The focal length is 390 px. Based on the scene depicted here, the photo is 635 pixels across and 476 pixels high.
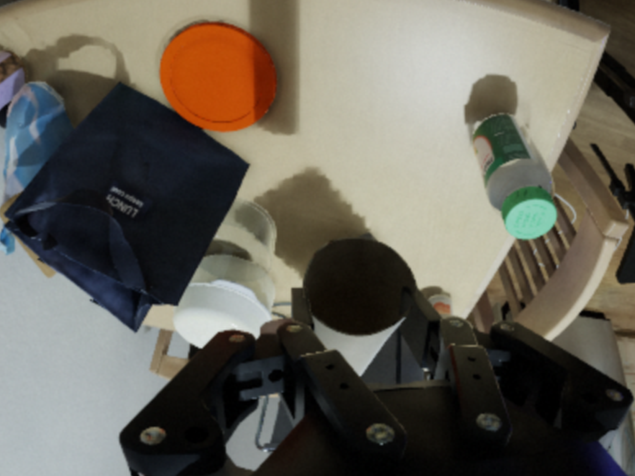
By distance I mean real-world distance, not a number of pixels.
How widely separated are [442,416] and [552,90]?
1.552ft

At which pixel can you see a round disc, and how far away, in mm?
(208, 54), 429 mm

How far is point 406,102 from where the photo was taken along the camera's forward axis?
1.501 feet

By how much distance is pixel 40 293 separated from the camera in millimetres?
673

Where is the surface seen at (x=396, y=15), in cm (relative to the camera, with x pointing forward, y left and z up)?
(37.8, -9.1, 24.8)

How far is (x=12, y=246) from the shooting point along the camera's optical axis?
43.6cm

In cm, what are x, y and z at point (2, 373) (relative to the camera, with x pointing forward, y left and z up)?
(54.8, 61.8, -25.8)

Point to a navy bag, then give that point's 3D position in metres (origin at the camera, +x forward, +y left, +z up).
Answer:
(105,229), at (0.390, 0.237, 0.012)

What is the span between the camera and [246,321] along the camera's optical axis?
2.188 feet

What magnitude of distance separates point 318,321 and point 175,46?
421 mm

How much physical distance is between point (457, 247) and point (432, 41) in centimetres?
35.3

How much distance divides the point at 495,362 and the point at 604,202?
0.471 metres

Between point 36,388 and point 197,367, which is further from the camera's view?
point 36,388

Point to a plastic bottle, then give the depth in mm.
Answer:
(504, 143), 396 mm

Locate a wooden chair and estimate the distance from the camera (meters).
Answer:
(580, 264), 0.516 meters

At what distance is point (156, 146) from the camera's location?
18.27 inches

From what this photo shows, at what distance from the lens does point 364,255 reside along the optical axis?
18.3cm

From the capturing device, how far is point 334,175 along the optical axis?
22.07 inches

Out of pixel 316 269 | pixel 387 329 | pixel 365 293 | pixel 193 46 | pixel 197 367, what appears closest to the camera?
pixel 197 367

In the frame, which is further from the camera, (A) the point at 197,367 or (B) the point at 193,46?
(B) the point at 193,46

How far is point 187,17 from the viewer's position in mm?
401
